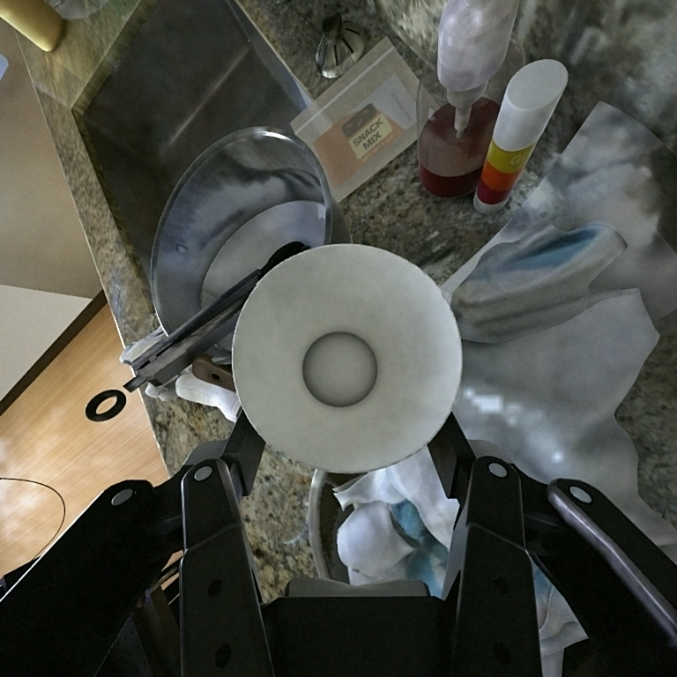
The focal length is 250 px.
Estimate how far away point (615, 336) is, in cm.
15.6
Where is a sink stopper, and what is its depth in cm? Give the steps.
Location: (335, 46)
Endpoints: (320, 42), (363, 50)
Apparent size = √((363 − 320)² + (50 − 42)²) = 44 px
True size ≈ 5.6 cm
Depth = focal length × true size ÷ apparent size = 250 × 5.6 ÷ 44 = 31.8 cm
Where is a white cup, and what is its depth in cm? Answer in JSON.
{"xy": [359, 386], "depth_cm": 19.2}
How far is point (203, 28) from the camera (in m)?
0.54
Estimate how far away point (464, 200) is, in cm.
25.5
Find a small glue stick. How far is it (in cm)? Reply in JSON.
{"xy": [529, 96], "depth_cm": 14.2}
